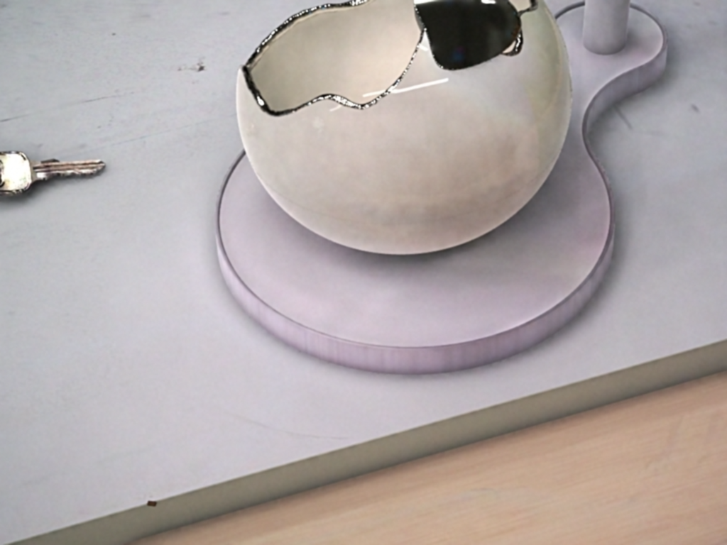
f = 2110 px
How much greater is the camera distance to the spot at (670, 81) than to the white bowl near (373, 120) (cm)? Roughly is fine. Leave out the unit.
17
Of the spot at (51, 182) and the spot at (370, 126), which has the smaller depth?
spot at (370, 126)
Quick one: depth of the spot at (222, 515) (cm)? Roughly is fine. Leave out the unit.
81
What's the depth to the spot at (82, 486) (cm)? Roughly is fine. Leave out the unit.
80
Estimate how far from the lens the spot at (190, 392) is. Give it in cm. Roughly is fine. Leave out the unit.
83
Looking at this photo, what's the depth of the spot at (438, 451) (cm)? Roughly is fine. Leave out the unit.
83
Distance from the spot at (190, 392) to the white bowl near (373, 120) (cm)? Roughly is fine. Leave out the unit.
13
